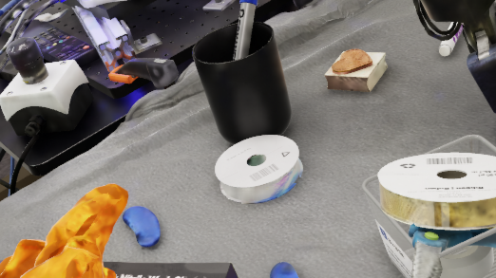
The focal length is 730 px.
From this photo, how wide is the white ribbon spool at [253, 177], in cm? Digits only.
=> 7.7
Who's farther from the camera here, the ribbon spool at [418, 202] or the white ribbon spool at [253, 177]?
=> white ribbon spool
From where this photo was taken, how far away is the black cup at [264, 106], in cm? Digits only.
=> 71.1
